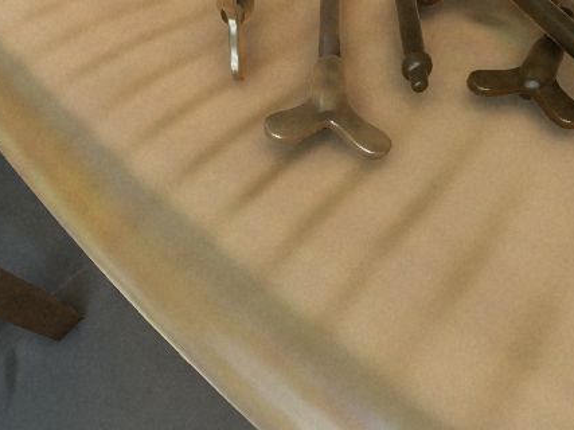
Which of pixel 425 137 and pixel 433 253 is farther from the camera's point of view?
pixel 425 137

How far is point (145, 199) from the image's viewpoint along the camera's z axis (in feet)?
0.340

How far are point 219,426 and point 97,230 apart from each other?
39.3 cm

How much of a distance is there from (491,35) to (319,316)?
0.119 metres

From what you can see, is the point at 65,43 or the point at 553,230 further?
the point at 65,43

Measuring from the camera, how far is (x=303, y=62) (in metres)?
0.132

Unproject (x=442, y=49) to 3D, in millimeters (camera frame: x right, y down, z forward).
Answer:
(51, -54, 139)

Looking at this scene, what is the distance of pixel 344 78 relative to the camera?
0.374ft

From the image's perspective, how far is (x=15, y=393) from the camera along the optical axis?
1.501ft

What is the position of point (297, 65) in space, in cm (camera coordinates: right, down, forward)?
(0.3, -4.6, 13.1)

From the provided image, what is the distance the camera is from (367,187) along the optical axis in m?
0.103

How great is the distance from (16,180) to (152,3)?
22.34 inches

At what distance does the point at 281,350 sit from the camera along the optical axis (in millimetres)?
85

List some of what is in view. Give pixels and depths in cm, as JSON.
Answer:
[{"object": "dark tension rod", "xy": [409, 32], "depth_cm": 12.7}, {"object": "metal fitting", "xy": [238, 18], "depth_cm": 11.6}]

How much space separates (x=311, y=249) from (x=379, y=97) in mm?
56

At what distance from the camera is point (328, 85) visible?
10.9 centimetres

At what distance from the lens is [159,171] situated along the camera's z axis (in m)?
0.107

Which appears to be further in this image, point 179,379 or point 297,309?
point 179,379
